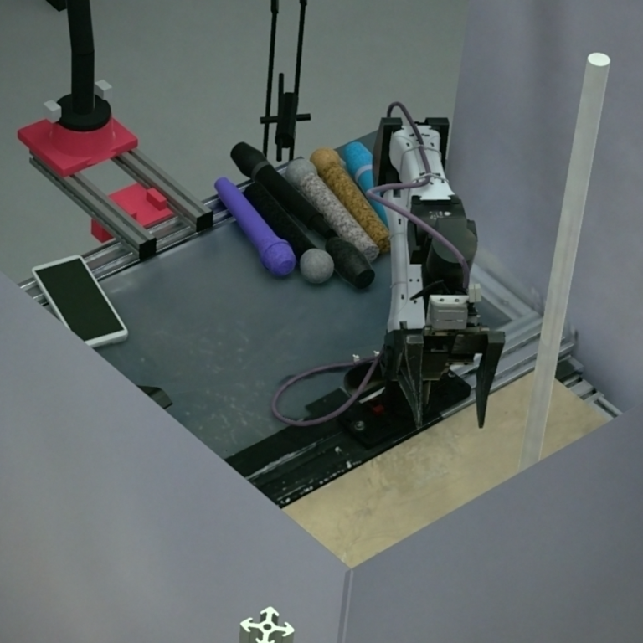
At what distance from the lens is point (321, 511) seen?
315.6cm

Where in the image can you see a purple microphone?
(275, 253)

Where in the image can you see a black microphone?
(273,182)

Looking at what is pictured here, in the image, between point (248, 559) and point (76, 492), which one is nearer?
point (248, 559)

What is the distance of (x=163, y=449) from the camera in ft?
6.43

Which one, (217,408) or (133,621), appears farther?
(217,408)

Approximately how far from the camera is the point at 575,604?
6.956 ft

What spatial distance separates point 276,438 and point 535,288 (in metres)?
0.48

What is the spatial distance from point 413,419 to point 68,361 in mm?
1311

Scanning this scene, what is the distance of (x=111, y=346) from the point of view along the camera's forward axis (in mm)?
3364

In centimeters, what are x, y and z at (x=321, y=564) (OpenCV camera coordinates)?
(0.0, 19.0, 184.7)

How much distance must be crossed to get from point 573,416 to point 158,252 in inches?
26.67

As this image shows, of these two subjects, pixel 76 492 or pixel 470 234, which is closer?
pixel 76 492

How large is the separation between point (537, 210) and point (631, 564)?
4.270 feet

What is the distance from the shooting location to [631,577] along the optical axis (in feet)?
7.11

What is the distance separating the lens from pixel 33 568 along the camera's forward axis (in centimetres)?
224.9

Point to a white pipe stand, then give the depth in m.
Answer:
(537, 403), 2.967 m

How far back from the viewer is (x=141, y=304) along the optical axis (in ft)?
11.28

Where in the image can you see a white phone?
(70, 273)

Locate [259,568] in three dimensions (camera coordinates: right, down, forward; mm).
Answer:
(-50, 201, 1921)

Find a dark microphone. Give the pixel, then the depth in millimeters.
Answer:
[347, 259], 3481 millimeters

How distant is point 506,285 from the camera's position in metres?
3.52
